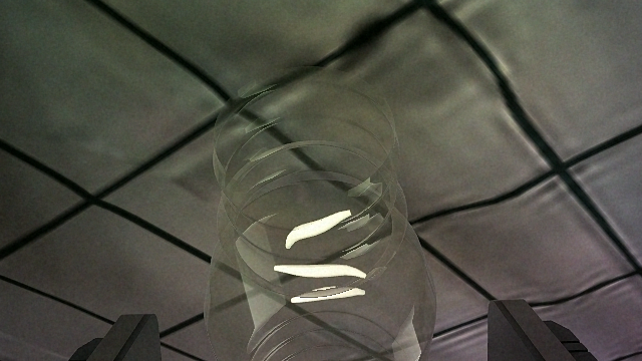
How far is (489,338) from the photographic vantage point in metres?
0.149

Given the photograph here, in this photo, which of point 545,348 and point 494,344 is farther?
point 494,344

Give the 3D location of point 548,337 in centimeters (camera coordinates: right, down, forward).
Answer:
(4.2, 2.9, 12.5)

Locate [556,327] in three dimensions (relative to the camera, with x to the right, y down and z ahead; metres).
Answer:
(0.048, 0.030, 0.139)

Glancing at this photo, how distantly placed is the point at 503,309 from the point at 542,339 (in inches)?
0.60

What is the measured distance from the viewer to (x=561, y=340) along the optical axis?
5.24 inches

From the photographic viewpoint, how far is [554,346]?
0.122 metres

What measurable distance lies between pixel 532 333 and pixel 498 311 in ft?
0.045

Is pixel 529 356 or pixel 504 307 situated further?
pixel 504 307

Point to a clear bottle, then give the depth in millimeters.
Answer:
[278, 288], 92 millimeters

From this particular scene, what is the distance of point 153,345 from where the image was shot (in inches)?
5.71

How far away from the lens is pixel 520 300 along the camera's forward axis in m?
0.144

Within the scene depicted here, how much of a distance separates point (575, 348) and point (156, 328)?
86 millimetres

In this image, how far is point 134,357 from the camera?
131 millimetres

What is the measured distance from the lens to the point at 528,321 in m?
0.133

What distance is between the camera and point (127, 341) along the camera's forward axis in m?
0.131
